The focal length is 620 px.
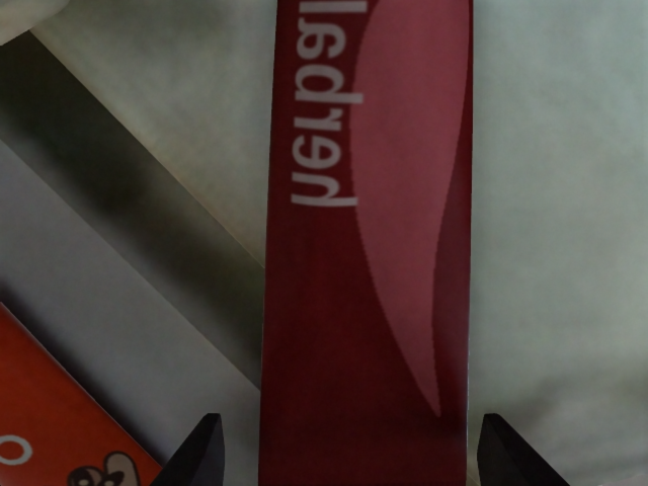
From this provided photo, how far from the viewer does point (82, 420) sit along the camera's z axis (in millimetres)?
152

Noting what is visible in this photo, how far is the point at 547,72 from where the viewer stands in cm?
12.4

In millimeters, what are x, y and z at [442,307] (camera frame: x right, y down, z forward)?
(24, 13, 125)

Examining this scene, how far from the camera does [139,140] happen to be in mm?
160

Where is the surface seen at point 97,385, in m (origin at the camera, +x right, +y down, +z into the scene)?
(-0.058, 0.037, 0.159)

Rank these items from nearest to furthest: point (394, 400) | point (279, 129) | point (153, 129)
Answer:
point (279, 129) → point (394, 400) → point (153, 129)

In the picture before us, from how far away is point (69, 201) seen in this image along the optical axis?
13.5 cm

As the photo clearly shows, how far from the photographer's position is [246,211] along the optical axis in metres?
0.156

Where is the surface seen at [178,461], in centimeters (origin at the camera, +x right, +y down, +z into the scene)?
(-2.6, 3.9, 11.1)

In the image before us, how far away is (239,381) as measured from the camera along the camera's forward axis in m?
0.144

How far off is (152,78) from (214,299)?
0.181 ft

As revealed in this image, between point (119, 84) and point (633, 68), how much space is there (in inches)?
4.50

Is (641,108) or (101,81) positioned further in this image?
(101,81)

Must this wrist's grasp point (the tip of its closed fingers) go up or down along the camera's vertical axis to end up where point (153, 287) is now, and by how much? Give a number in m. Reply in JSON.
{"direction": "up", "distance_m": 0.032}

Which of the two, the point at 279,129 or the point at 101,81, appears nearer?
the point at 279,129

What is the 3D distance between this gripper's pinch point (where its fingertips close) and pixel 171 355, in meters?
0.046

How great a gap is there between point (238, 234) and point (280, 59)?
0.064 meters

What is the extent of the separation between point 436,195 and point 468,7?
3.3 centimetres

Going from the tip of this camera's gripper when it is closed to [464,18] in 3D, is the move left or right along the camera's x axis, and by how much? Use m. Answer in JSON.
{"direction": "right", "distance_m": 0.017}

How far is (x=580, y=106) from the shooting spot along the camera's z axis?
124 mm

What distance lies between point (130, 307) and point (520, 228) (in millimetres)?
91

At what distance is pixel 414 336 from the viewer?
126mm

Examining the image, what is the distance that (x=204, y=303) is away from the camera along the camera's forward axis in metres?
0.146

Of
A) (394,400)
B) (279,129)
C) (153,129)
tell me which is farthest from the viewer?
(153,129)

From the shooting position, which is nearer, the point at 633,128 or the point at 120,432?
the point at 633,128

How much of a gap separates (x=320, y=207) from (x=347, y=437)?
0.056 metres

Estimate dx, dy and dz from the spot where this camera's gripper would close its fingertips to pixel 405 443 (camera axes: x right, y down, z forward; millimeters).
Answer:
(12, 4, 4)
